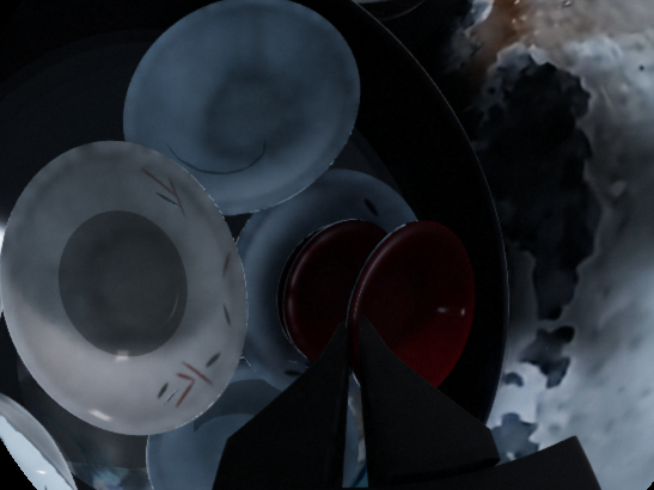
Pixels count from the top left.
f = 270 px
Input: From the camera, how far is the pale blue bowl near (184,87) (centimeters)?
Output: 14.9 cm
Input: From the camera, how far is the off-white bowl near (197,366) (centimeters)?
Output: 12.9 cm
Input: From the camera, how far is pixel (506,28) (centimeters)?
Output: 18.0 cm
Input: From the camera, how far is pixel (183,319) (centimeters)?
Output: 15.1 cm
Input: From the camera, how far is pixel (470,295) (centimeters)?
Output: 14.7 cm
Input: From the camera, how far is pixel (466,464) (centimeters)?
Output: 2.9 cm
